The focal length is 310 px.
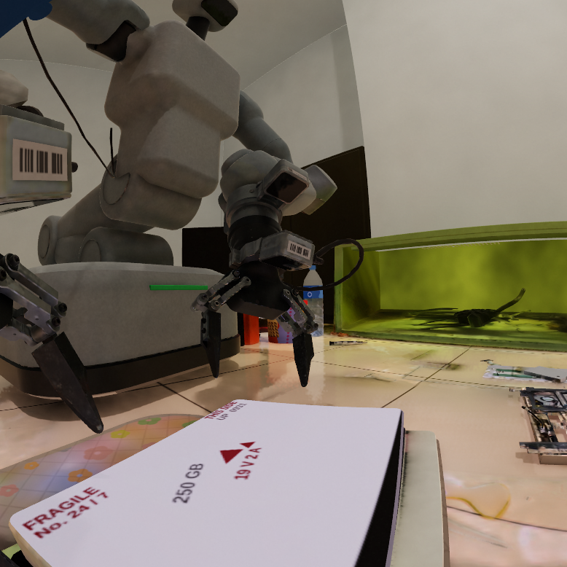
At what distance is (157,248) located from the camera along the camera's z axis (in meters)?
0.67

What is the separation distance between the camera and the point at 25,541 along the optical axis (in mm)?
73

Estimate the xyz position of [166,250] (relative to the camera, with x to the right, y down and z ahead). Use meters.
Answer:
(-0.274, -0.081, 0.697)

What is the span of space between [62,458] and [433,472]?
396 millimetres

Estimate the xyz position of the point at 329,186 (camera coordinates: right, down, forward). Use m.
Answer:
(0.105, -0.229, 0.708)

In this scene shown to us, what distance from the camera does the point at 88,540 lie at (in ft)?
0.29

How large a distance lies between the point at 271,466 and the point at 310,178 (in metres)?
0.62

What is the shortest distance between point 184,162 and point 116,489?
550 mm

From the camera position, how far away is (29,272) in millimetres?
118

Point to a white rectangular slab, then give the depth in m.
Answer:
(266,521), 0.119 m

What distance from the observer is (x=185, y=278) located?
0.60 meters

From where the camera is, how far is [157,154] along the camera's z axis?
1.635ft

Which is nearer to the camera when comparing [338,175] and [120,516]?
[120,516]

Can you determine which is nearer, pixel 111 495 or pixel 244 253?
pixel 111 495

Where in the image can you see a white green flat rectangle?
[509,374]

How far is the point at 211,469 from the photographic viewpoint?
6.75 inches

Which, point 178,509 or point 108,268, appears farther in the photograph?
point 108,268

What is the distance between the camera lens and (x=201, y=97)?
55.7 centimetres
